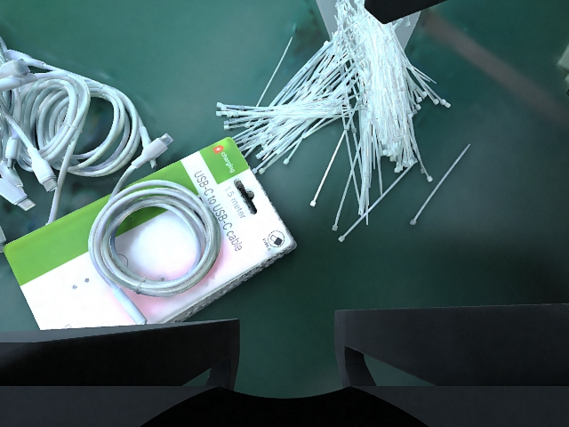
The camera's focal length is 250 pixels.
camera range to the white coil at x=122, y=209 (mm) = 171
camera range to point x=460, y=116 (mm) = 250
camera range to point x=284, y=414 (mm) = 14
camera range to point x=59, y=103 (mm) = 209
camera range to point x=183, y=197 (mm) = 177
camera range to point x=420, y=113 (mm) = 246
